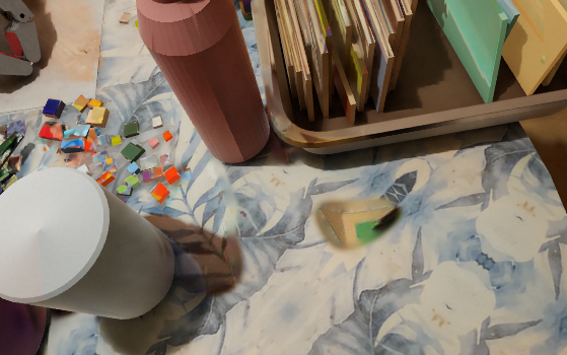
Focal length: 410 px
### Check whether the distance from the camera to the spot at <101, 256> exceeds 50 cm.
No.

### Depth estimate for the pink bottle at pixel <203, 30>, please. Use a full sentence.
The photo places the pink bottle at pixel <203, 30> at a depth of 30.4 cm.

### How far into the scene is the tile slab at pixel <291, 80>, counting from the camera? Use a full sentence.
The camera sees the tile slab at pixel <291, 80> at a depth of 47.5 cm.

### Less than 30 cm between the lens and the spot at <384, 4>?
No.

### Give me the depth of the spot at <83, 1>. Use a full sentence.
The distance between the lens and the spot at <83, 1> is 62.3 cm.

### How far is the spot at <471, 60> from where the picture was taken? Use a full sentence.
From where the picture was taken, the spot at <471, 60> is about 48.0 cm away.

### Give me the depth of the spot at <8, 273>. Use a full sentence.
The spot at <8, 273> appears at a camera distance of 29.0 cm.

